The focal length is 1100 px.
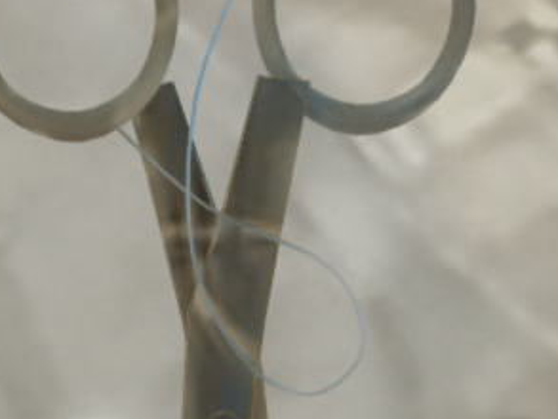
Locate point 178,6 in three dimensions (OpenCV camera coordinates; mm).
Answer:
(-10, -21, 112)

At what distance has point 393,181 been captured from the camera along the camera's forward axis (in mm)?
111

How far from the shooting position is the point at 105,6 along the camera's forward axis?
11.2 centimetres

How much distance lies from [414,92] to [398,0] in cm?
1.0

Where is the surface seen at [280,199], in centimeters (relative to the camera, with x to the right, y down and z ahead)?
(0.0, -0.1, 10.9)

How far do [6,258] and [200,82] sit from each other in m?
0.026

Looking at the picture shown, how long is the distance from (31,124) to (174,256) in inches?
0.76

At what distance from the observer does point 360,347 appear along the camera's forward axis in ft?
0.344

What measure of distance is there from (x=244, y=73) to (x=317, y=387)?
0.107 ft

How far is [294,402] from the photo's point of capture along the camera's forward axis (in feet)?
0.360

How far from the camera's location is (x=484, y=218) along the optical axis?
0.111 metres

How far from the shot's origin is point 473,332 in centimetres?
11.0

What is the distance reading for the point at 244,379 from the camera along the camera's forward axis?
4.25 inches

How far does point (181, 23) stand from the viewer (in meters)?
0.112

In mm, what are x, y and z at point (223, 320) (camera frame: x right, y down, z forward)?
(-5, 11, 108)

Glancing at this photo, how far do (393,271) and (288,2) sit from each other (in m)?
0.029

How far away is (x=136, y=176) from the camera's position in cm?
11.1
